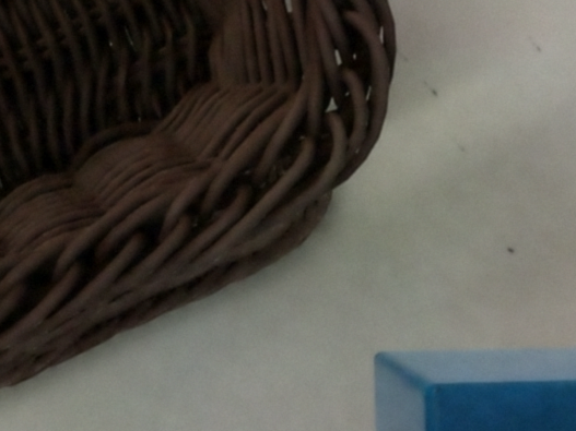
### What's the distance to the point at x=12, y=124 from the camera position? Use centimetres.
~21.5 centimetres

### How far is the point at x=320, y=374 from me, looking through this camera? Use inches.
~11.7 inches

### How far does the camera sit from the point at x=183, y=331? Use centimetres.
~29.8 centimetres

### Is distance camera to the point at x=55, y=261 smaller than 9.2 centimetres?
no

